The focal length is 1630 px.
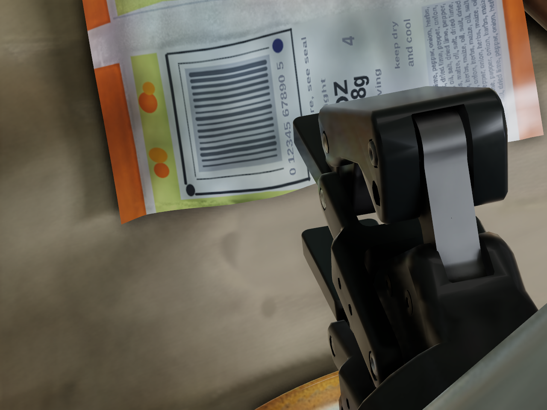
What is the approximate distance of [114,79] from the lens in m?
0.498

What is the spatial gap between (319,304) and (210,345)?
0.035 m

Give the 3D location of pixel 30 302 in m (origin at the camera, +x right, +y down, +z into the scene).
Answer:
(-0.073, 0.029, 0.492)

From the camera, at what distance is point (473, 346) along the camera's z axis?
1.009ft

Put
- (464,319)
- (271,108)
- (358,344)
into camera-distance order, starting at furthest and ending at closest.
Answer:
(271,108)
(358,344)
(464,319)

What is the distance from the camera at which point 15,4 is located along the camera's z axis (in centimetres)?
52.0

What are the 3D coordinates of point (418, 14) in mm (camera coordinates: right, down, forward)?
(44, -58, 495)

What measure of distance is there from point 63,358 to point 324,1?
13.4cm

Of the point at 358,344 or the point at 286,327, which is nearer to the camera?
the point at 358,344

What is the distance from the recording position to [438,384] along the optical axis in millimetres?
302

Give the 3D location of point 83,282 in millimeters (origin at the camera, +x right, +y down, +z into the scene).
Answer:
(-57, 24, 494)

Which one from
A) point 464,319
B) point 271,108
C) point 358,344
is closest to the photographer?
point 464,319

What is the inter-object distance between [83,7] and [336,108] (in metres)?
0.183

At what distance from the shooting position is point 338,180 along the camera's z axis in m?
0.385

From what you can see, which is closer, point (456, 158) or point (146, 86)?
point (456, 158)

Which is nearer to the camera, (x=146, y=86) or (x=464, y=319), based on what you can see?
(x=464, y=319)

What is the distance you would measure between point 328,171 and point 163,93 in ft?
0.350

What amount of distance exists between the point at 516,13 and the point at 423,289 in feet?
0.651

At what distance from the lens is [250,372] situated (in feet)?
1.606

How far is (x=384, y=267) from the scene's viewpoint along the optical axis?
35.4cm

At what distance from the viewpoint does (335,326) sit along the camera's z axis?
407mm

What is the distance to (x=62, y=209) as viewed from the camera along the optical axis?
1.643 ft

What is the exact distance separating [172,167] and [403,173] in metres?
0.173
